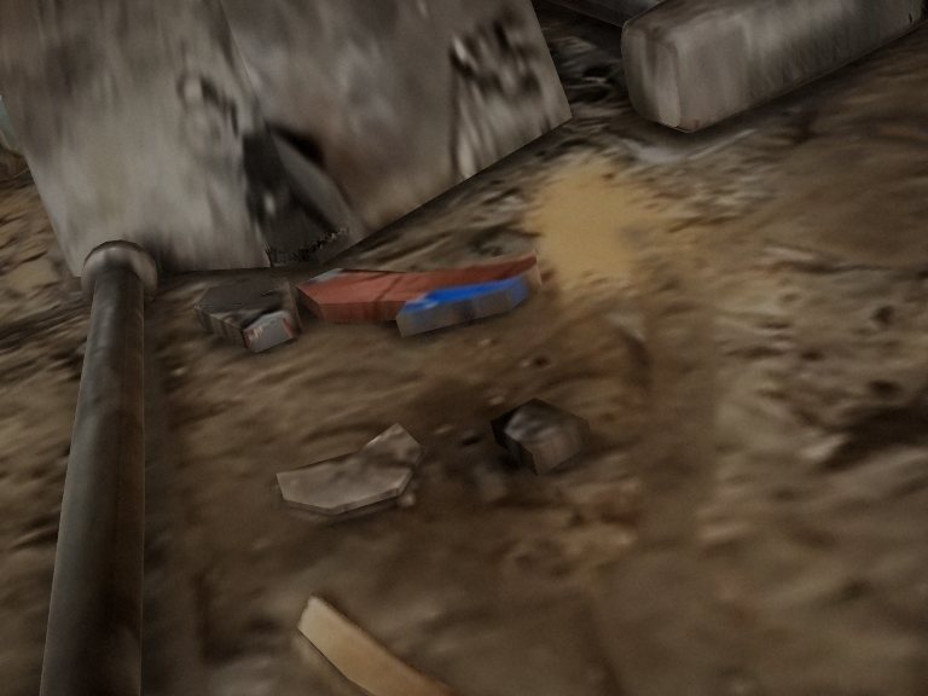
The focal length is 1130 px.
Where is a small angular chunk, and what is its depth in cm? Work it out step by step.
Location: (518, 428)
Edges: (509, 451), (572, 413)
Apparent span = √((572 - 509)² + (451 - 413)²) = 74 px
True span ≈ 1.5 cm
Distance = focal length × true span / apparent span = 1130 × 1.5 / 74 = 22.9 cm
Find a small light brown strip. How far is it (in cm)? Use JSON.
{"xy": [331, 628], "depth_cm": 19.1}
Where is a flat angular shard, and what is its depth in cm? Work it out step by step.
Location: (384, 459)
Edges: (287, 505), (423, 448)
Apparent span = √((423 - 287)² + (505 - 448)²) = 147 px
True span ≈ 3.0 cm
Distance = focal length × true span / apparent span = 1130 × 3.0 / 147 = 23.1 cm
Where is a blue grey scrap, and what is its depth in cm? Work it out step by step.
Location: (450, 300)
Edges: (308, 308), (541, 285)
Apparent span = √((541 - 308)² + (308 - 285)²) = 234 px
True span ≈ 6.2 cm
Distance = focal length × true span / apparent span = 1130 × 6.2 / 234 = 29.9 cm
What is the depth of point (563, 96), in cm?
35.3
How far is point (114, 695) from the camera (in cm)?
17.4
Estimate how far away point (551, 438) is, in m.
0.216
